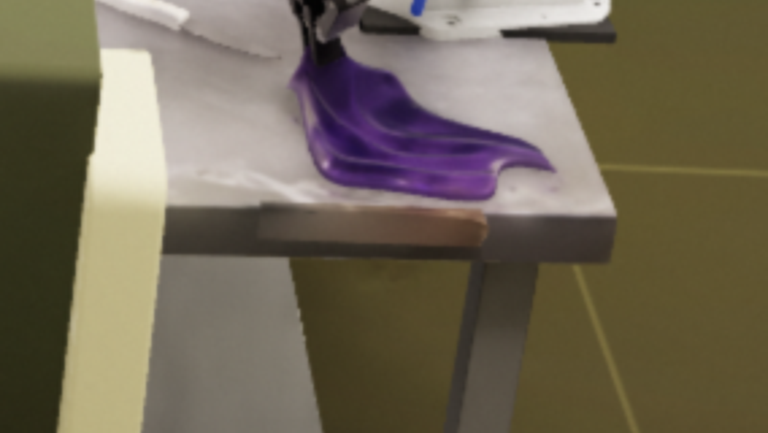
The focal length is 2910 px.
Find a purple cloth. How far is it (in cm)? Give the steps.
Pixel: (371, 147)
Edge pixels: (286, 86), (492, 195)
Span in the image = √((492 − 286)² + (195 − 86)²) = 233 px
Physical span ≈ 17.3 cm
Depth = focal length × physical span / span in the image = 2910 × 17.3 / 233 = 216.1 cm
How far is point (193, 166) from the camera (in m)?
2.022
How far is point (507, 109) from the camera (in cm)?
215.0
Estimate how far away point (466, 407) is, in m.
2.110
